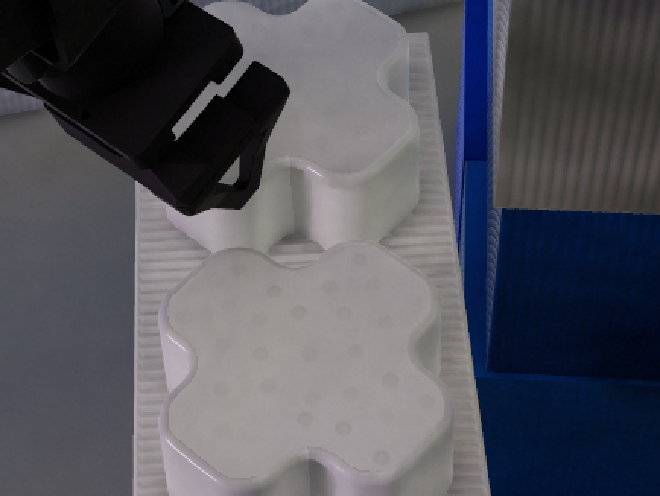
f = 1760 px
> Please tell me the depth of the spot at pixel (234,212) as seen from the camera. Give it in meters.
Its depth is about 0.787 metres.
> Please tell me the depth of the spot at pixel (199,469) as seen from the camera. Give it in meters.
Its depth is about 0.691 metres.
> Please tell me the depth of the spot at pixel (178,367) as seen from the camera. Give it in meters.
Its depth is about 0.739 metres.
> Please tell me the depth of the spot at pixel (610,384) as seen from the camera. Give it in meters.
Its depth is about 0.948 metres.
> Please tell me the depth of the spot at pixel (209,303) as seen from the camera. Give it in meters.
Its depth is about 0.736 metres.
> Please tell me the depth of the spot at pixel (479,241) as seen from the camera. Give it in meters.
Its depth is about 1.005 metres.
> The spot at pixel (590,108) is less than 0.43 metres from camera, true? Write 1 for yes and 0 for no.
0
